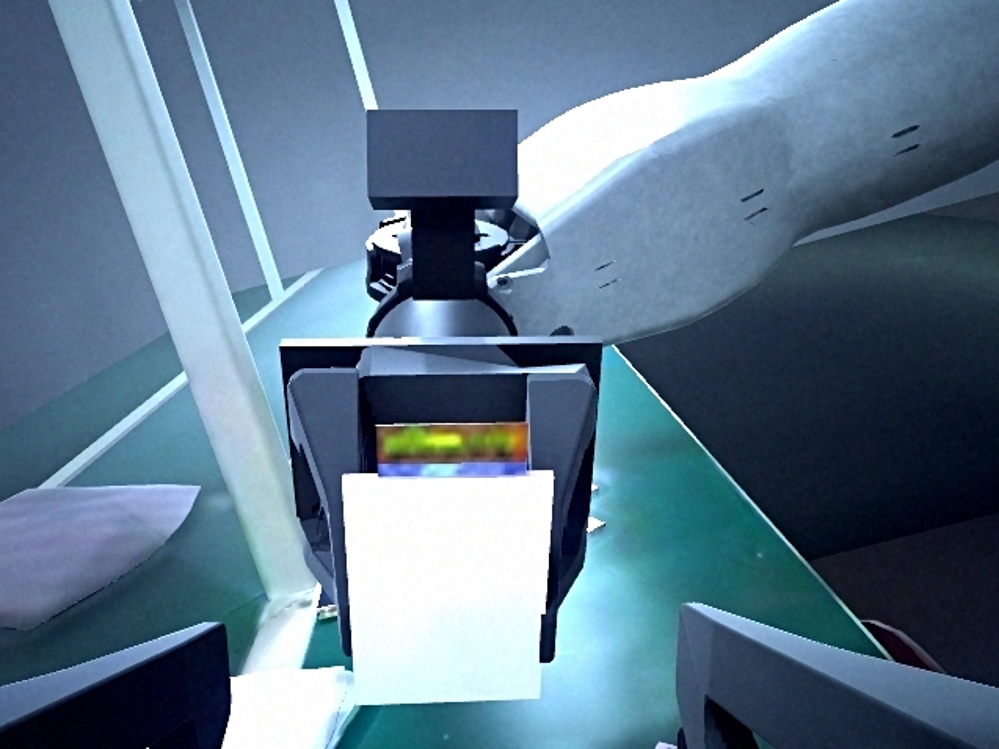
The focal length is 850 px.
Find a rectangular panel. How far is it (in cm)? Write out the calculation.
Pixel: (417, 527)
Edges: (346, 565), (548, 560)
Span in the image = √((548 − 346)² + (565 − 560)²) = 202 px
True span ≈ 4.4 cm
Depth = focal length × true span / span in the image = 850 × 4.4 / 202 = 18.5 cm
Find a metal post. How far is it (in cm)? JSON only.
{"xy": [99, 71], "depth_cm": 55.3}
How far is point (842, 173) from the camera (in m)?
0.381
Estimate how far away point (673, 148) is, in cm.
35.0
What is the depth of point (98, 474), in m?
1.196
